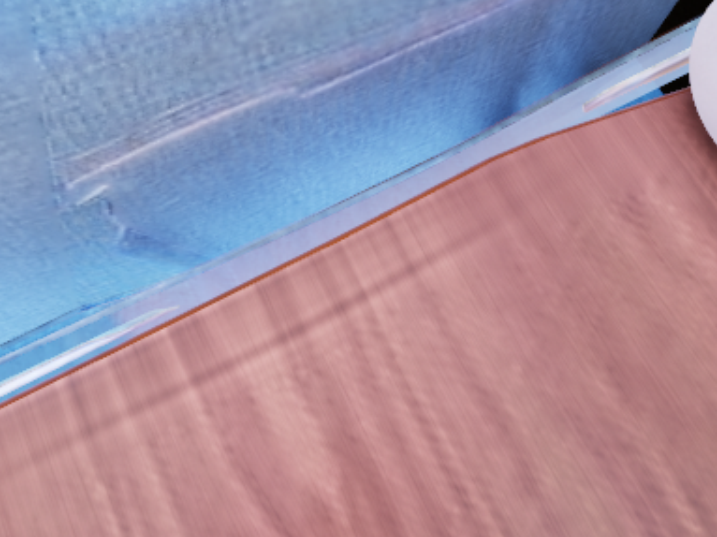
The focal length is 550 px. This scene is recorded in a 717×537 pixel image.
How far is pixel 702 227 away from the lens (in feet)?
0.631

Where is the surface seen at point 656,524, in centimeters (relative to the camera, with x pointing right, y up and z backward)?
(8.9, -7.7, -16.8)

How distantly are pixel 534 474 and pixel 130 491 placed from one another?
0.126 meters

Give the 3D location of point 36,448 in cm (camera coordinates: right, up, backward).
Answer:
(-10.3, -5.8, -17.0)

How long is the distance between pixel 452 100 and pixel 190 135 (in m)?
0.200

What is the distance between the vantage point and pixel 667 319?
0.184m

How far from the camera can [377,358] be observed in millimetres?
179

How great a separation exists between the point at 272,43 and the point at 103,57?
0.087 m

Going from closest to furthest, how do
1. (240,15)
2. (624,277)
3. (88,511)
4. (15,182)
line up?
1. (88,511)
2. (624,277)
3. (240,15)
4. (15,182)

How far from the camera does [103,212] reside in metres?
0.344

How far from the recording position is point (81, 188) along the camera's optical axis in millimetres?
317

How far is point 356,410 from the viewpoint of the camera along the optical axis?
6.88 inches

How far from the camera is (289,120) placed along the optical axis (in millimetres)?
351

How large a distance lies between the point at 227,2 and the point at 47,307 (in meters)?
0.288

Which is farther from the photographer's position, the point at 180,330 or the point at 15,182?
the point at 15,182

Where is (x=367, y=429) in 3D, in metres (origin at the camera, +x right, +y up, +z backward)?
(0.003, -0.051, -0.173)

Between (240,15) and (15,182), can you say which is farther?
(15,182)

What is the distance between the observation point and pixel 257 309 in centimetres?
18.3

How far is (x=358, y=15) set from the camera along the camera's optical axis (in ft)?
1.000

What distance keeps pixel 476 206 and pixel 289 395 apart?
9.1cm

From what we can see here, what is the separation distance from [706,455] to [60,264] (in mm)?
383

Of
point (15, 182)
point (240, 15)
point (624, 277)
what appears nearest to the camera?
point (624, 277)

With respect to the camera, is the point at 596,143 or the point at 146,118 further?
the point at 146,118
